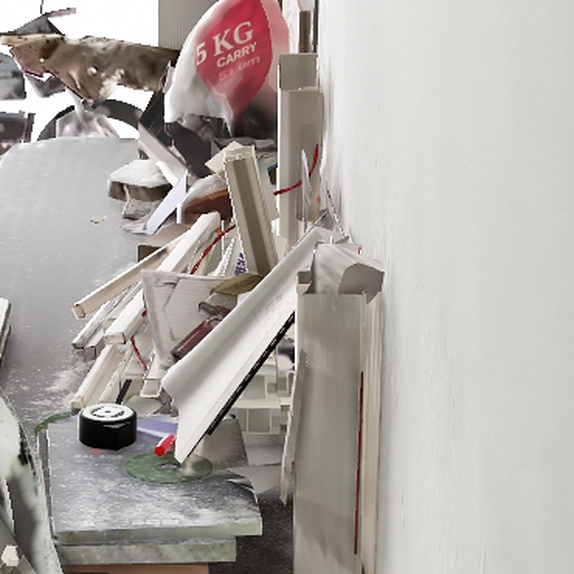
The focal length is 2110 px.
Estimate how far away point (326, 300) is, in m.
1.820
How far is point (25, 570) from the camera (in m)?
1.509
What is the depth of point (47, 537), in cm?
153.1
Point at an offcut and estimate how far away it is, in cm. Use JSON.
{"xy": [210, 222], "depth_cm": 289.0}
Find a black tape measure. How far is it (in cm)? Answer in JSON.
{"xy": [95, 422], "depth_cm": 204.9}
